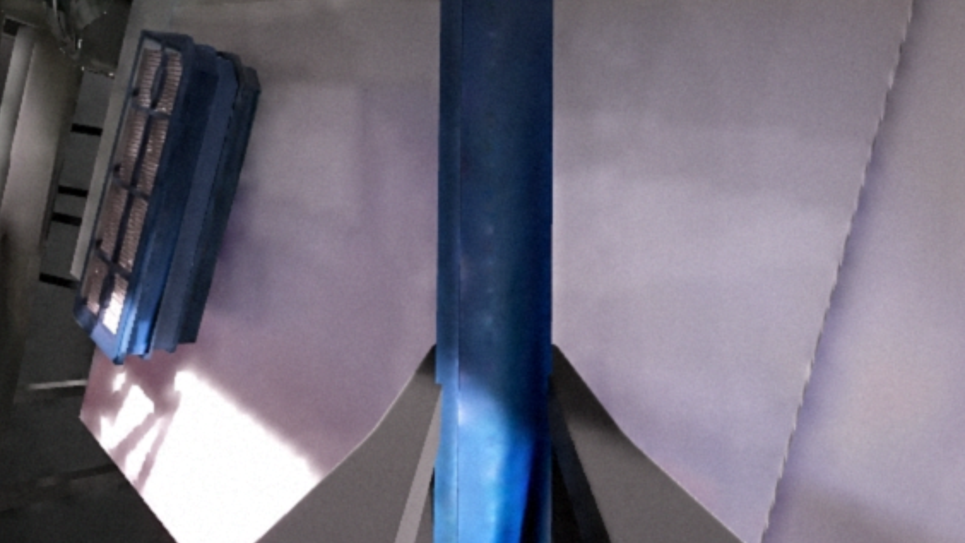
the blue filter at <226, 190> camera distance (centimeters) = 37.0
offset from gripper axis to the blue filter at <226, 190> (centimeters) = 17.8 to the left; 8.8 down
